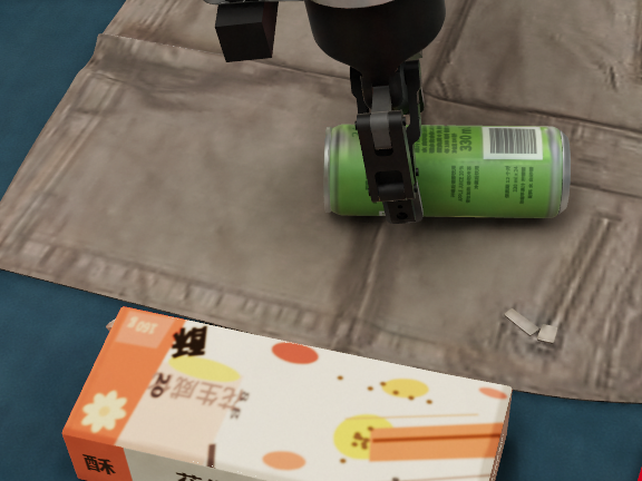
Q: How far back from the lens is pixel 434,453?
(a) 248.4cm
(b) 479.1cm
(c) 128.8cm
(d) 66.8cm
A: d
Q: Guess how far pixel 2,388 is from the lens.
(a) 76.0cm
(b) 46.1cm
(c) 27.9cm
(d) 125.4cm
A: a
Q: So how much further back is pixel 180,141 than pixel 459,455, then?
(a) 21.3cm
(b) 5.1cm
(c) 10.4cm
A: a
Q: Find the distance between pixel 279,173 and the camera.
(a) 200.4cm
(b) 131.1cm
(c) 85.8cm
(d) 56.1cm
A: c
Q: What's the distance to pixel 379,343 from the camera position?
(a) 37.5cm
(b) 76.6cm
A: b
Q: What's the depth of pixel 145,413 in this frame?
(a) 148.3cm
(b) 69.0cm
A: b
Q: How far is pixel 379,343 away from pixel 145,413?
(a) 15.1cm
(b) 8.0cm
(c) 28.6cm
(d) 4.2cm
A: a
